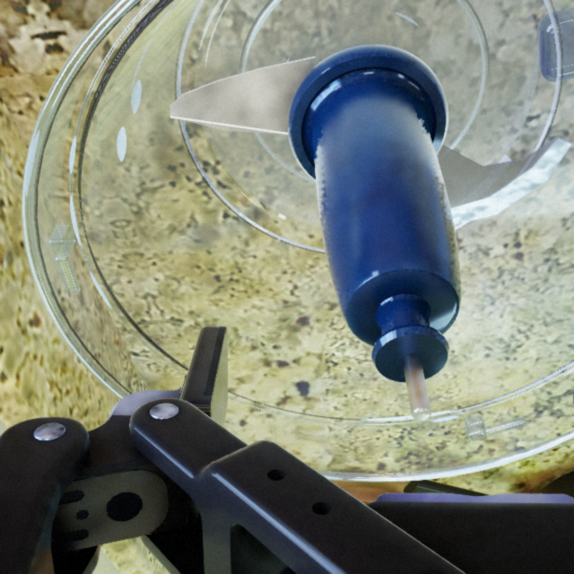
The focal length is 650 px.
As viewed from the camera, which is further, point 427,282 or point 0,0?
point 0,0

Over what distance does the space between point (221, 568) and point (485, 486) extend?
1.599 ft

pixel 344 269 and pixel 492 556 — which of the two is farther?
pixel 344 269

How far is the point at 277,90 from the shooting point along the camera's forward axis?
0.26 meters

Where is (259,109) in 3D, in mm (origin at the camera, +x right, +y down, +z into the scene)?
(-11, -73, 266)

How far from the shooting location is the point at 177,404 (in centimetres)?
11.3

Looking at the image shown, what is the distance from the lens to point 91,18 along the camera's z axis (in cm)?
28.1

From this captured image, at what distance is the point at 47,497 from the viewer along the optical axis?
92 millimetres

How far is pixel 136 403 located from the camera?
12.4 centimetres

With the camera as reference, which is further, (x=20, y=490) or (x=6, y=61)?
(x=6, y=61)

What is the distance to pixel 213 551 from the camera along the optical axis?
95 mm

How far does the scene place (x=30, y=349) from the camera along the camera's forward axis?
309 mm

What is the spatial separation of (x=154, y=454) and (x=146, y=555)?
1.181ft

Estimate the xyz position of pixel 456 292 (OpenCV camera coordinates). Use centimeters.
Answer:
(4.7, 0.2, 18.0)

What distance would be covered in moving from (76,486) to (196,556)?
0.079ft

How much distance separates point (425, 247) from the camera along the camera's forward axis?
179 millimetres
